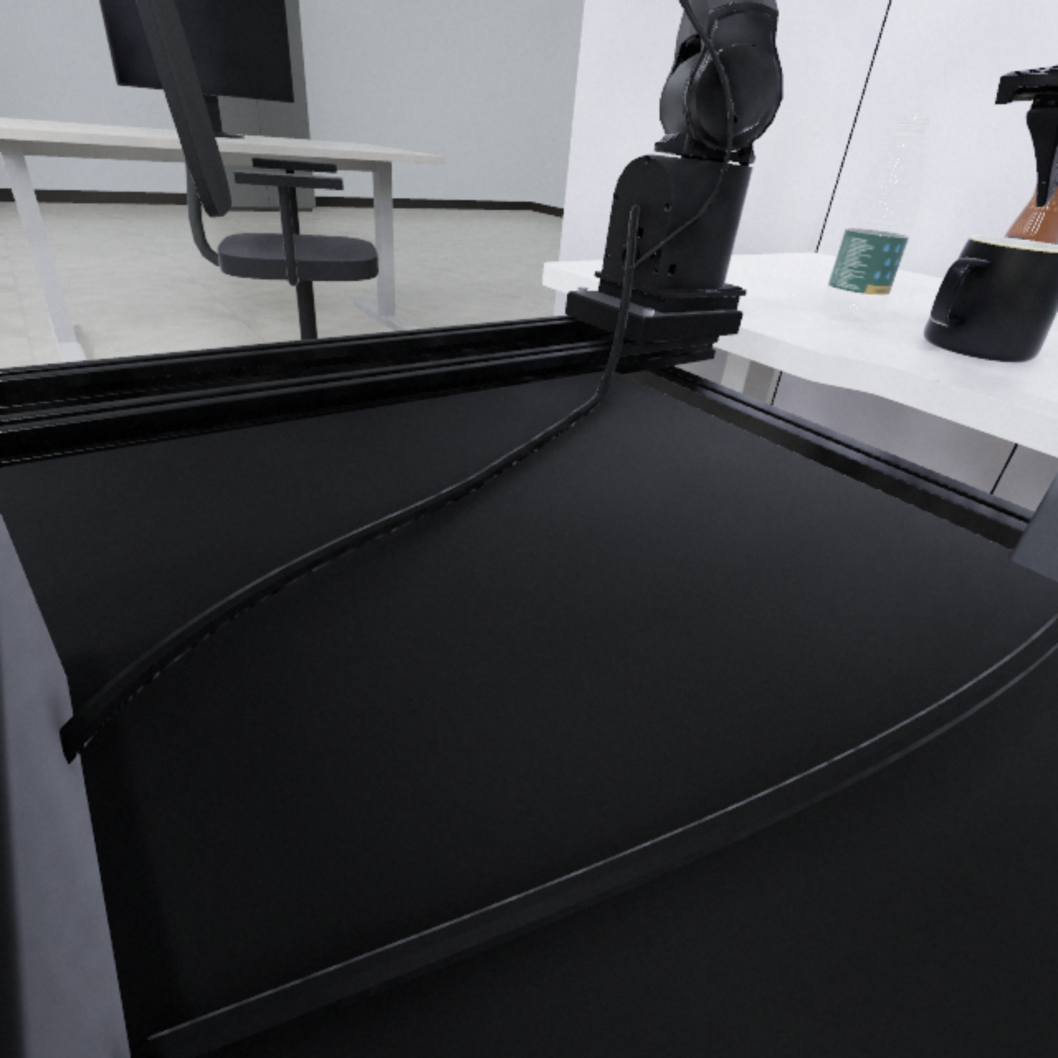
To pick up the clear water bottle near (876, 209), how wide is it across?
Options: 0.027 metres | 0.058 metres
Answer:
0.058 metres
